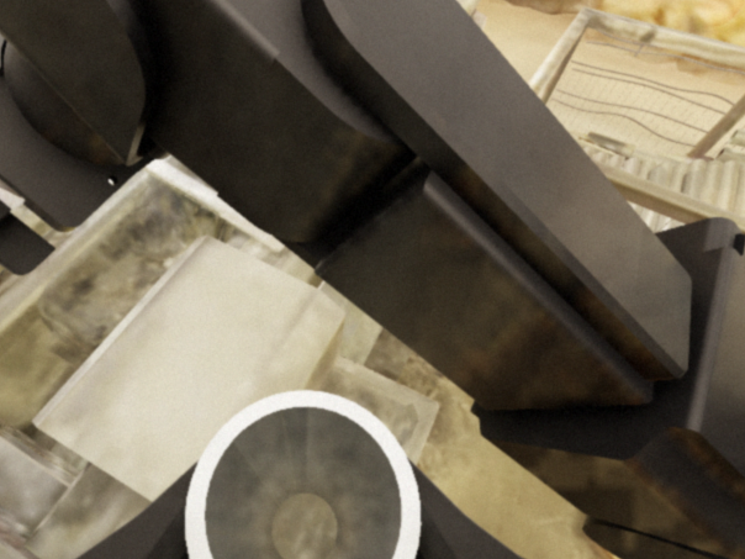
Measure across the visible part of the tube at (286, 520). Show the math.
True size ≈ 4.4 cm
Edges: (185, 520), (420, 520)
Size in pixels = 420 - 185 = 235 px
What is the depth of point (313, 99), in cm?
8.6
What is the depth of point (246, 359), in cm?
19.9
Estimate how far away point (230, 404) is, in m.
0.188
